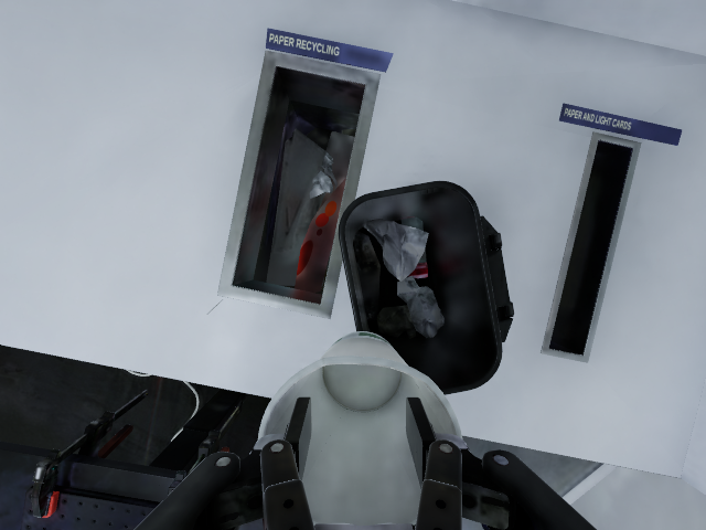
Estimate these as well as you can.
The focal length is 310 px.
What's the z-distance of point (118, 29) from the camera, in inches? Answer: 16.7 in
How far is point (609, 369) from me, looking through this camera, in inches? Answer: 17.5 in
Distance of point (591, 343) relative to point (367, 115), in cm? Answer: 45.7 cm
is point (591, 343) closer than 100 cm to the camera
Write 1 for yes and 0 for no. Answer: 1
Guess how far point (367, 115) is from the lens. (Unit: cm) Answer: 42.8 cm
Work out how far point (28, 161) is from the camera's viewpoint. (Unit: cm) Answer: 42.9 cm
